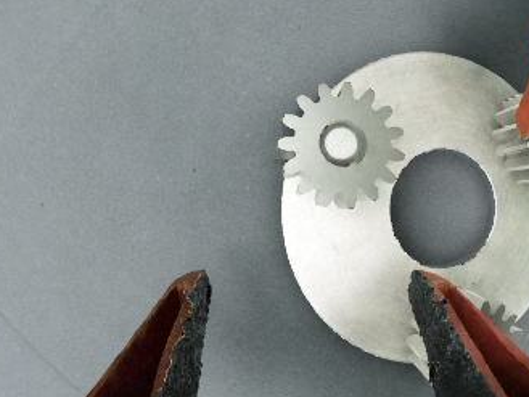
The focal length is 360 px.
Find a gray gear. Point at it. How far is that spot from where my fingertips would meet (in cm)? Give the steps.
Where the fingertips would meet: pixel (312, 291), depth ≈ 10.2 cm
Gray gear: pixel (348, 184), depth ≈ 11.4 cm
Ahead = object depth − fingertip depth = 11.4 − 10.2 = 1.2 cm
Right of the fingertips ≈ 1.2 cm
Down from the fingertips ≈ -3.1 cm
Distance = √(ahead² + right² + down²) = √(1.2² + 1.2² + (-3.1)²) = 3.5 cm
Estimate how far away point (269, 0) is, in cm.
15.1
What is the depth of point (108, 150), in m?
0.149
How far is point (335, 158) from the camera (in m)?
0.116
